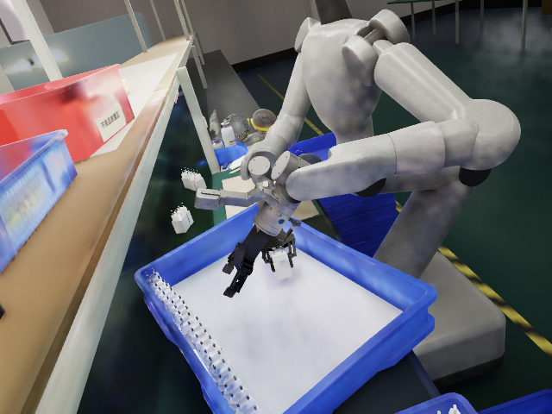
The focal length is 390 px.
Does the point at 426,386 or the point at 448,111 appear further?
the point at 448,111

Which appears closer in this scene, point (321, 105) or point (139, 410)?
point (139, 410)

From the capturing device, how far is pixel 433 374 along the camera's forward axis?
1.328 m

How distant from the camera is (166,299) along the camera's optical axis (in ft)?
2.905

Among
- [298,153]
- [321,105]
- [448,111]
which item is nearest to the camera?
[448,111]

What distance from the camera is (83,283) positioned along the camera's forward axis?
298mm

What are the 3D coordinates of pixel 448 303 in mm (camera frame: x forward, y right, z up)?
(1396, 622, -347)

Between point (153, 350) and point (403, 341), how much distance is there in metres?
0.540

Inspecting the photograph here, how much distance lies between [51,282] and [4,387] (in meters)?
0.100

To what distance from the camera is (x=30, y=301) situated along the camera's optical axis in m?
0.283

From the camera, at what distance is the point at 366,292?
2.773 feet

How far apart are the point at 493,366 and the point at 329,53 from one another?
3.971 ft

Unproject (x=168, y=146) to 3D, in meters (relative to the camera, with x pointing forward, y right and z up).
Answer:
(2.339, -0.650, 0.368)

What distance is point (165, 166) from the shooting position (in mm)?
2004

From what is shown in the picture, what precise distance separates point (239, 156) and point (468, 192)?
972mm

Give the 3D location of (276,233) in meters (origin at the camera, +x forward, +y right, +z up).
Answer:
(0.727, 0.001, -0.050)

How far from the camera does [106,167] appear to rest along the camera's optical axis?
54.4 cm

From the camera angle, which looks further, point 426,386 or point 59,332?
point 426,386

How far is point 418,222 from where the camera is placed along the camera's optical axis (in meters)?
1.265

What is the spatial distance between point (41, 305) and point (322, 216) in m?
0.954

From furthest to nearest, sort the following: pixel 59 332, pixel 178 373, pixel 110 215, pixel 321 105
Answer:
pixel 321 105 > pixel 178 373 > pixel 110 215 > pixel 59 332

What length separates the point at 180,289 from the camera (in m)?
1.019

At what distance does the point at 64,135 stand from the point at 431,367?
130.5cm
